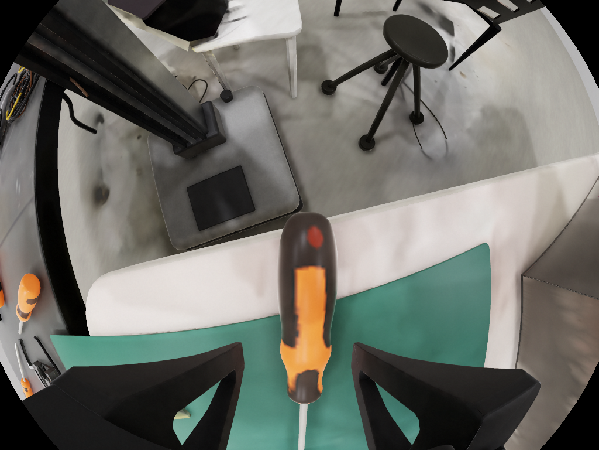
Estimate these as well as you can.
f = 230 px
Determine the axial distance between the fingertips and the spot at (x=263, y=366). Roughly is fine.
=> 3cm.
Is the spot at (x=317, y=440) to your left, gripper-wise? Answer yes or no.
=> No.
Estimate how far the spot at (x=263, y=366) sits to the left or right of the gripper tips. Roughly is fine.
=> 2cm to the left.
I wonder which is closer to the gripper fingertips, the orange screwdriver at pixel (x=308, y=329) or the spot at (x=485, y=335).
=> The orange screwdriver at pixel (x=308, y=329).
If the hand keeps moving straight where it points, how far until the fingertips are level with the spot at (x=317, y=440)? Roughly is fine.
=> 4cm.
In the image, to point at the spot at (x=317, y=440), up or down for the end effector?
=> Down.
